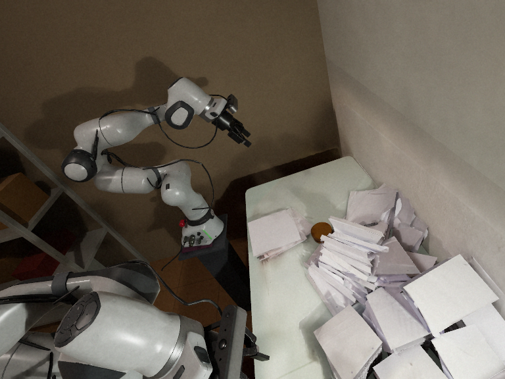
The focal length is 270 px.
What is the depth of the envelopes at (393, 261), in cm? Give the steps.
Actual span ≈ 13.1 cm
Endpoints: (372, 274), (406, 254)
Apparent span = √((406 − 372)² + (274 − 254)²) = 39 px
Distance = focal length × actual span ÷ apparent span = 270 × 13.1 ÷ 39 = 90.7 cm
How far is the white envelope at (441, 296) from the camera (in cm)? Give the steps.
Actual span ≈ 18.7 cm
Endpoints: (416, 313), (477, 273)
Apparent span = √((477 − 416)² + (313 − 273)²) = 73 px
Distance = focal length × actual span ÷ apparent span = 270 × 18.7 ÷ 73 = 69.2 cm
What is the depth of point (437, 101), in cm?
65.4
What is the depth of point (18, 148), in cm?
153.2
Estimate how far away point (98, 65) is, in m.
1.342
